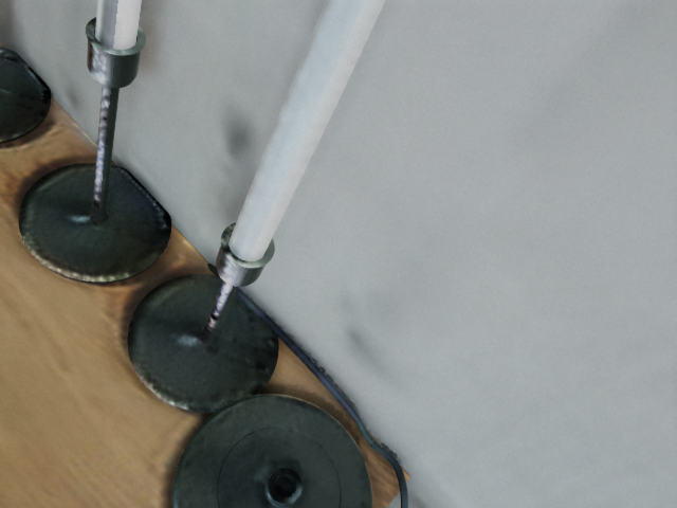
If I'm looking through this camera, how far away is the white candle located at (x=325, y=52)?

10.7 in

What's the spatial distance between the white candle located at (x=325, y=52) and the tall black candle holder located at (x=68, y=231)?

13.2 in

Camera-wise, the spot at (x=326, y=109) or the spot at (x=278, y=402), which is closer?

the spot at (x=326, y=109)

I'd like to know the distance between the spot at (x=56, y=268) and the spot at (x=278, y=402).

7.8 in

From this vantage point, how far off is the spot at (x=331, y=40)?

10.5 in

